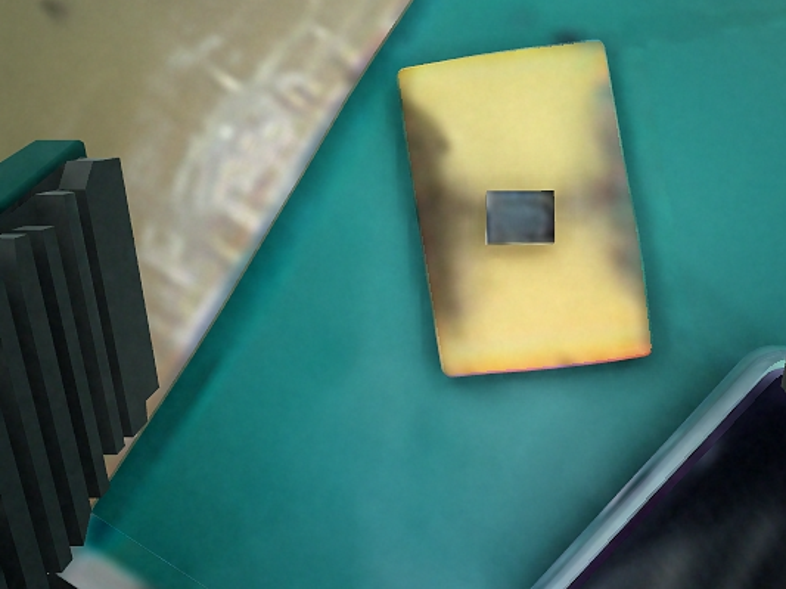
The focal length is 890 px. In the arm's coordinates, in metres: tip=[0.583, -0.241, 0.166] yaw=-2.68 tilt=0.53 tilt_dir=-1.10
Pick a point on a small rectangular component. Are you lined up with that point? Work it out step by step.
Small rectangular component: at (533, 226)
Spot straight below the gripper: (462, 313)
Gap right in the picture ≈ 0.013 m
Gap up in the picture ≈ 0.016 m
Picture right, in the arm's axes = (cos(yaw), sin(yaw)) = (cos(-2.68), sin(-2.68)) = (-0.895, -0.445)
Picture up, in the arm's axes = (-sin(yaw), cos(yaw)) = (0.445, -0.895)
Move = gap right × picture right + gap up × picture up = 0.013 × (-0.895, -0.445) + 0.016 × (0.445, -0.895) = (-0.005, -0.020) m
Target = tip + move = (0.583, -0.241) + (-0.005, -0.020) = (0.578, -0.261) m
Distance to move = √((-0.005)² + (-0.020)²) = 0.021 m
Lined up (within 0.02 m)? 0.021 ≥ 0.02, so no
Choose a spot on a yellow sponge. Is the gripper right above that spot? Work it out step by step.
Yellow sponge: at (506, 108)
Spot straight below the gripper: (462, 313)
Gap right in the picture ≈ 0.009 m
Gap up in the picture ≈ 0.040 m
Picture right, in the arm's axes = (cos(yaw), sin(yaw)) = (cos(-2.68), sin(-2.68)) = (-0.895, -0.445)
Picture up, in the arm's axes = (-sin(yaw), cos(yaw)) = (0.445, -0.895)
Move = gap right × picture right + gap up × picture up = 0.009 × (-0.895, -0.445) + 0.040 × (0.445, -0.895) = (0.010, -0.040) m
Target = tip + move = (0.583, -0.241) + (0.010, -0.040) = (0.593, -0.281) m
Distance to move = √(0.010² + (-0.040)²) = 0.041 m
Lined up (within 0.02 m)? 0.041 ≥ 0.02, so no
